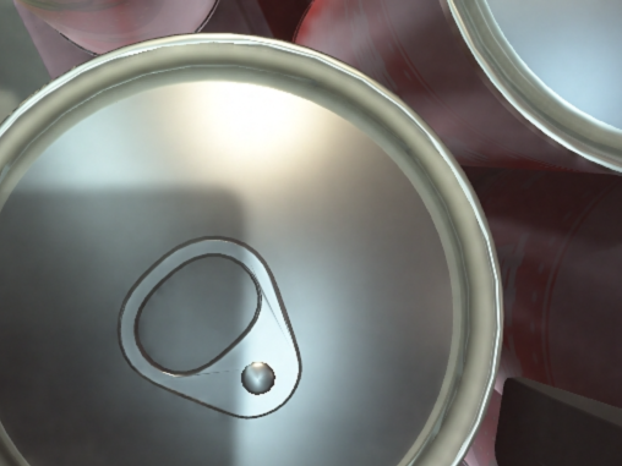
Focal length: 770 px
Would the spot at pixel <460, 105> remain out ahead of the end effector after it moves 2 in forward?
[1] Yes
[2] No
2
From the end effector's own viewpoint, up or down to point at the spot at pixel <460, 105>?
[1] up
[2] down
1
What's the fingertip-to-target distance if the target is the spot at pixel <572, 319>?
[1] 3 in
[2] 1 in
1
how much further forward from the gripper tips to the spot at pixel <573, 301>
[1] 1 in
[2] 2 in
1
